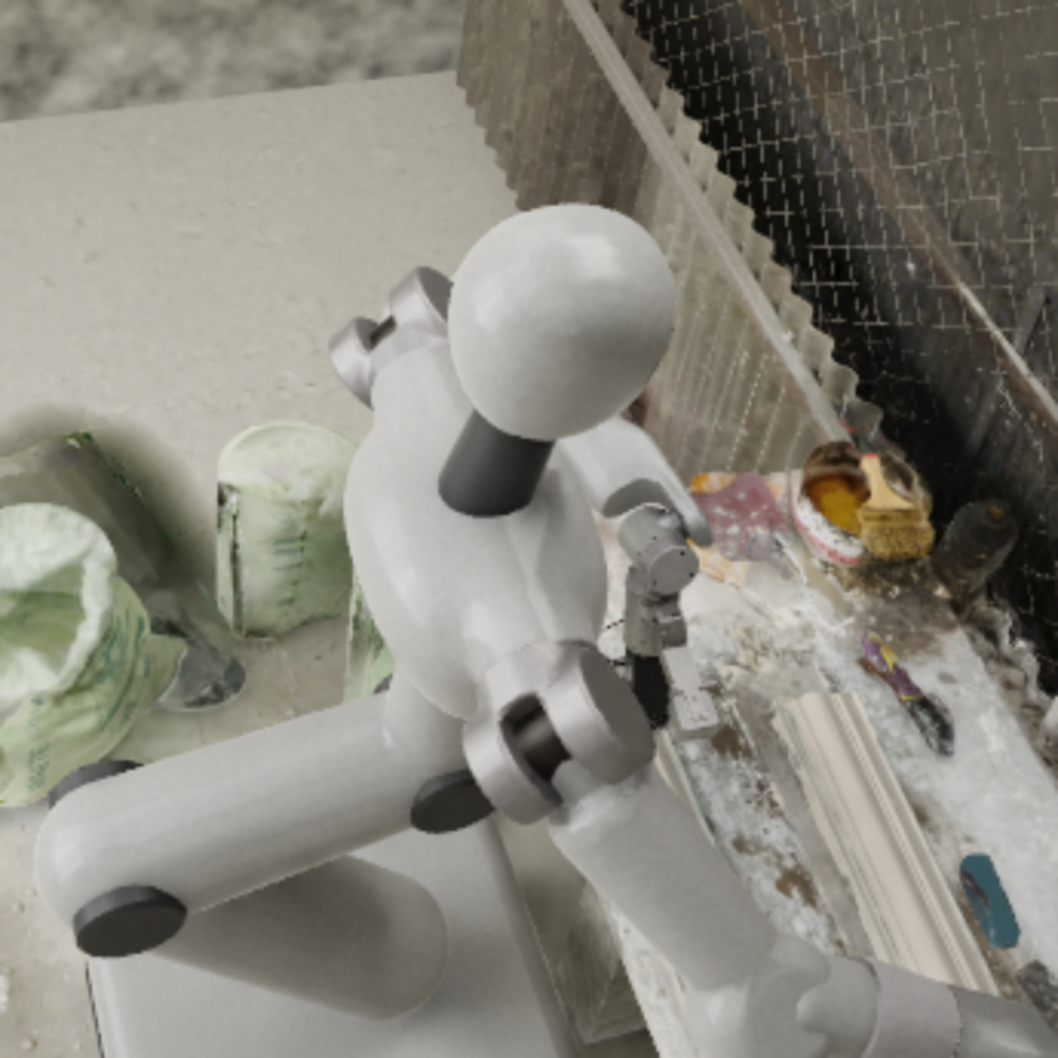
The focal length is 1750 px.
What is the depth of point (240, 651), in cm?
284.8
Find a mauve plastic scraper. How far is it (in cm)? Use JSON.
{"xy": [749, 507], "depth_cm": 222.4}
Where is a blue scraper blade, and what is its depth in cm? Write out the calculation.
Pixel: (985, 875)
Edge pixels: (969, 855), (1009, 947)
Size in the image = sqrt((1009 - 969)^2 + (947 - 855)^2) = 100 px
Physical size ≈ 10.5 cm
Depth = focal length * physical size / size in the image = 1750 * 10.5 / 100 = 183.8 cm
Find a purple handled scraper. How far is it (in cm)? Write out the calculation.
Pixel: (900, 679)
Edge pixels: (865, 631), (953, 747)
Size in the image = sqrt((953 - 865)^2 + (747 - 631)^2) = 146 px
Physical size ≈ 16.7 cm
Depth = focal length * physical size / size in the image = 1750 * 16.7 / 146 = 200.2 cm
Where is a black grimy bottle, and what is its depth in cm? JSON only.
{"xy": [961, 565], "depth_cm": 213.2}
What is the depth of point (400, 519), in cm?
148.4
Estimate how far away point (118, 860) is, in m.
1.696
